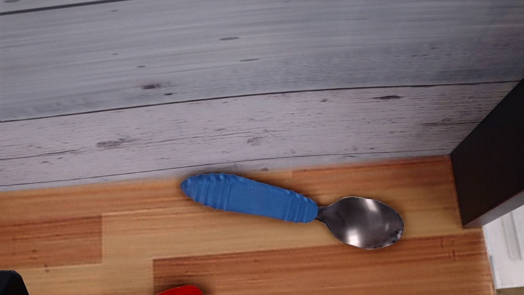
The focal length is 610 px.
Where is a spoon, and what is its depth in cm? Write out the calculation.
Position in the image: (384, 223)
Edges: (186, 178), (402, 232)
Size in the image = √((402 − 186)² + (232 − 178)²) = 223 px
Physical size ≈ 13.5 cm
Depth = focal length × physical size ÷ size in the image = 610 × 13.5 ÷ 223 = 36.9 cm
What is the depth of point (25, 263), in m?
0.373
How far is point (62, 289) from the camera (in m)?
0.368
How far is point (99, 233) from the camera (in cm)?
37.8
